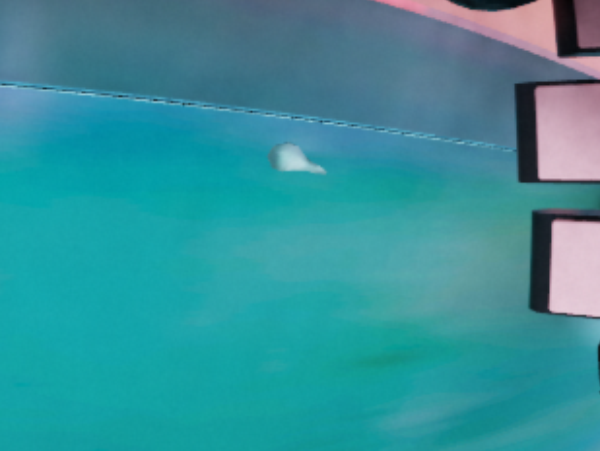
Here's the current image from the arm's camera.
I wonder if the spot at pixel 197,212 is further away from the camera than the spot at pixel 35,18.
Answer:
yes
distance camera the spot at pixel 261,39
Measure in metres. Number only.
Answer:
0.184
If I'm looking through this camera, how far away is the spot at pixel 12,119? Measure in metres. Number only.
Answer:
0.167
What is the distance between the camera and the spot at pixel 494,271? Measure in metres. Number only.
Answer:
0.316
